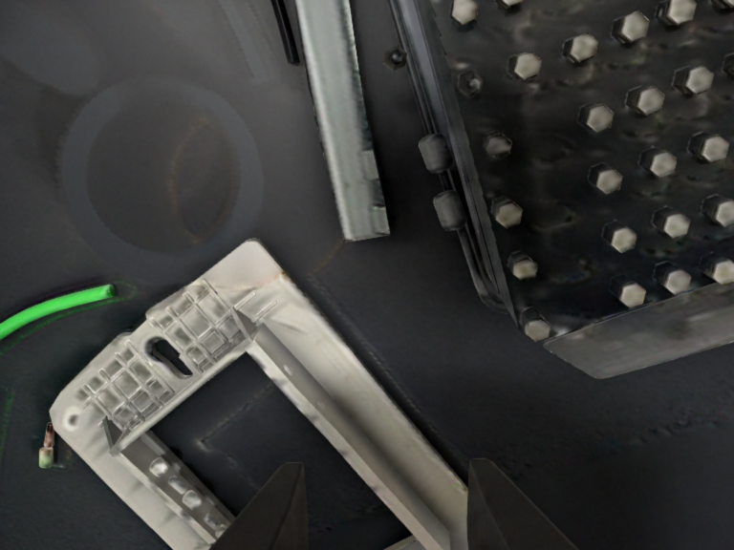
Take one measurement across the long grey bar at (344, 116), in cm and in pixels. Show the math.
True size ≈ 1.1 cm
Edge pixels: (315, 122), (367, 113)
Size in the image = √((367 − 315)² + (122 − 113)²) = 53 px
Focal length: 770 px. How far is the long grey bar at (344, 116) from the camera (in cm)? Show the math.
Distance from the camera = focal length × true size / size in the image = 770 × 1.1 / 53 = 16.0 cm
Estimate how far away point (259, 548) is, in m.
0.08
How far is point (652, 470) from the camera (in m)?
0.20
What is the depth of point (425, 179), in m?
0.18
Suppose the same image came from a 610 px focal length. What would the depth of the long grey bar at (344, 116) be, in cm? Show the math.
Distance from the camera = focal length × true size / size in the image = 610 × 1.1 / 53 = 12.7 cm
